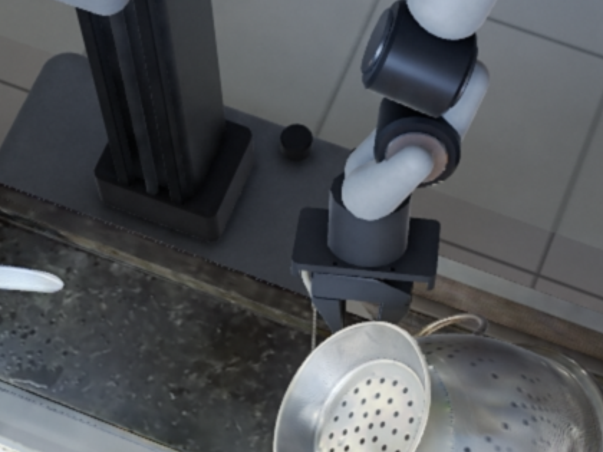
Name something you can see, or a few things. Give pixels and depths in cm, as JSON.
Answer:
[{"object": "steel colander", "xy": [432, 431], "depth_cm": 114.0}]

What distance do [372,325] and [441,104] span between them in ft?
0.516

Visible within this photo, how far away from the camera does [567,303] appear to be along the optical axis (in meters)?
1.439

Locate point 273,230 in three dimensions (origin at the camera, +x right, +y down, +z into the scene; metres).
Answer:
(-0.034, 0.005, 2.158)

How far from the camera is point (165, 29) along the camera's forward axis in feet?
5.695

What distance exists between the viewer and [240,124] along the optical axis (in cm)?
213.0

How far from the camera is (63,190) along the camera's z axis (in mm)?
2185

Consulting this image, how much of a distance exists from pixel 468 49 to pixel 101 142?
1.138 meters

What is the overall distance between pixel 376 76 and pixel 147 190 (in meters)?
0.981

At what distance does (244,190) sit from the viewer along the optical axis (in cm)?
218.1

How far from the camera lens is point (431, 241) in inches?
49.50

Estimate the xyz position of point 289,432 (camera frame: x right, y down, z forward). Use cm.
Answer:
(-0.8, 14.1, 120.5)

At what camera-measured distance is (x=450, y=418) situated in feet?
3.751

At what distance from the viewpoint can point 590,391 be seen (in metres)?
1.223

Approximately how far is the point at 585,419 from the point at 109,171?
40.13 inches
